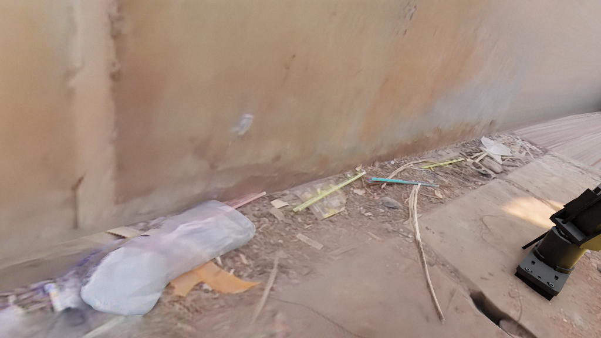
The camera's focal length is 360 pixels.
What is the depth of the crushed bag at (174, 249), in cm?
46.9
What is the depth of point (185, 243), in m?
0.457
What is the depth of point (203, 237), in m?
0.476
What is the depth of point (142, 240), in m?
0.443
